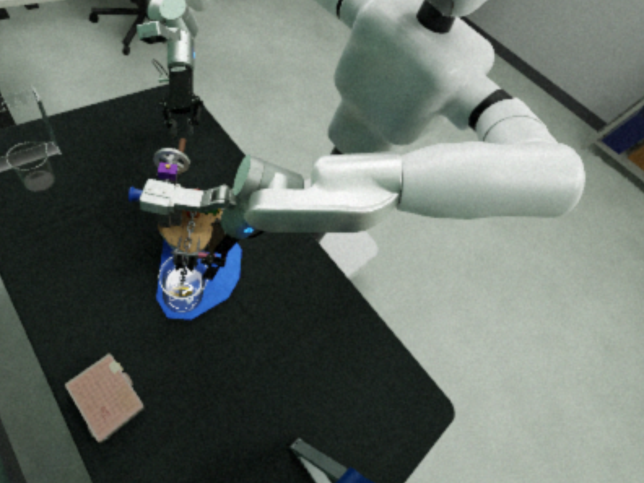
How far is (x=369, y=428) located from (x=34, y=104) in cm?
212.3

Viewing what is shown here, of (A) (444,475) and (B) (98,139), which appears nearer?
(B) (98,139)

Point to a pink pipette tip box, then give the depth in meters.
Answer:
(93, 387), 0.627 meters

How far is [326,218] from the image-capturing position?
0.438 m

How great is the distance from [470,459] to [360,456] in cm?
110.4

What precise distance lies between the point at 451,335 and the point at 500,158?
162.0 cm

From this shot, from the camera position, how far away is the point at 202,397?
0.730 m

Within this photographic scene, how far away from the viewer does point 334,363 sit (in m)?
0.856

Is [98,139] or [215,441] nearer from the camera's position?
[215,441]

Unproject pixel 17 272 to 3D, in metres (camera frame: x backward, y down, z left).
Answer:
(-0.703, 0.064, 0.638)

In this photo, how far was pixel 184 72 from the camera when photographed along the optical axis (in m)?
0.712

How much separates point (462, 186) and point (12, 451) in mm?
1518

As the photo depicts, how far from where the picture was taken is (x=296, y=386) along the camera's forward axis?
0.805m

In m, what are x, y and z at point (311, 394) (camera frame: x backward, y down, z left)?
(-0.808, 0.316, 0.032)

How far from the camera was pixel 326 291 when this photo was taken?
93.1cm

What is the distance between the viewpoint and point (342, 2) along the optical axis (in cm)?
76.5

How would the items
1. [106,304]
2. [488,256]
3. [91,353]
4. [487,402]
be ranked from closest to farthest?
[91,353] → [106,304] → [487,402] → [488,256]

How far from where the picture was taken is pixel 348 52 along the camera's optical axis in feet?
2.529
